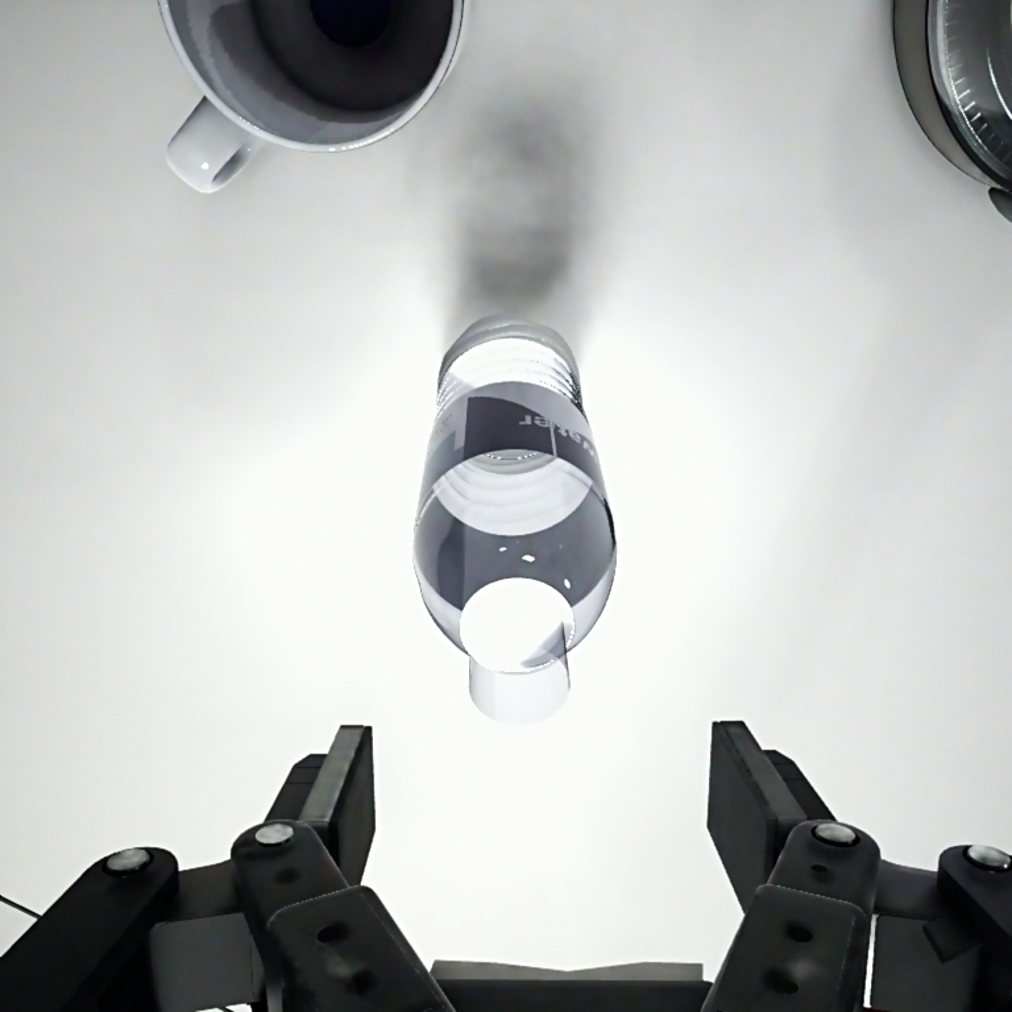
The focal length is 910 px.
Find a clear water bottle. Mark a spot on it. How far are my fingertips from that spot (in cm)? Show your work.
Where the fingertips would meet: at (542, 761), depth ≈ 18.0 cm
Clear water bottle: at (486, 527), depth ≈ 24.4 cm
Forward = object depth − fingertip depth = 24.4 − 18.0 = 6.4 cm
Right of the fingertips ≈ -1.2 cm
Down from the fingertips ≈ -4.5 cm
Distance = √(forward² + right² + down²) = √(6.4² + (-1.2)² + (-4.5)²) = 7.9 cm
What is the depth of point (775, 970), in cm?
9.4
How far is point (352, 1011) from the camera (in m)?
0.088
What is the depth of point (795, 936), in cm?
10.0
